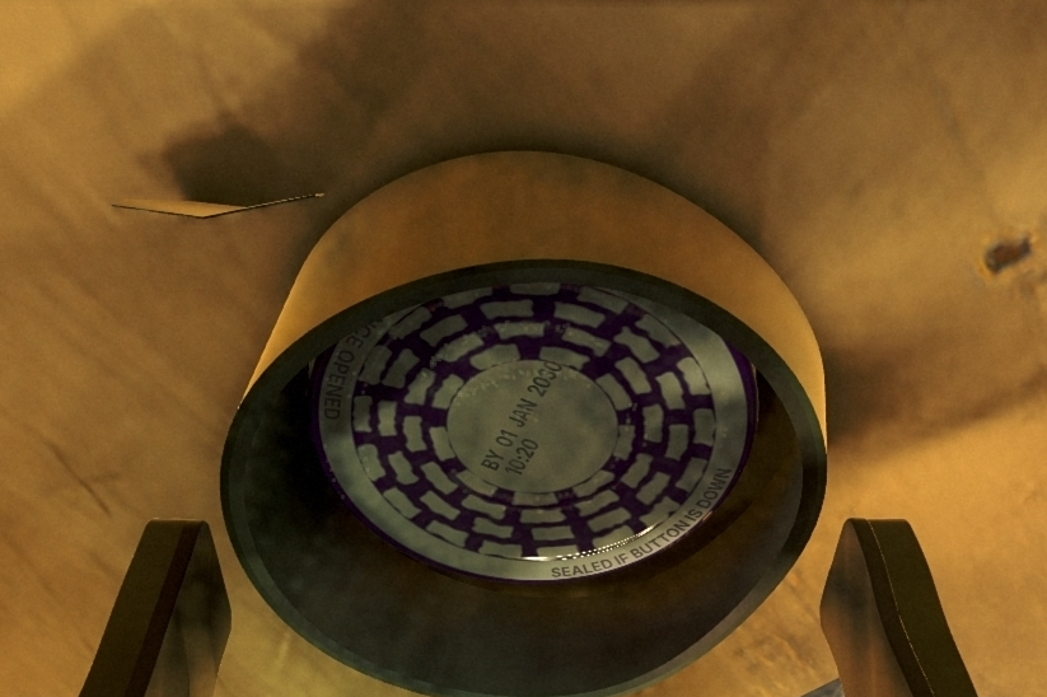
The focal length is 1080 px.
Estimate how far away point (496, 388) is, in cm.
15.4
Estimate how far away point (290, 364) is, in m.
0.127
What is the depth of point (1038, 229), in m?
0.146
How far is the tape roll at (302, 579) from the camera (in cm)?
14.9
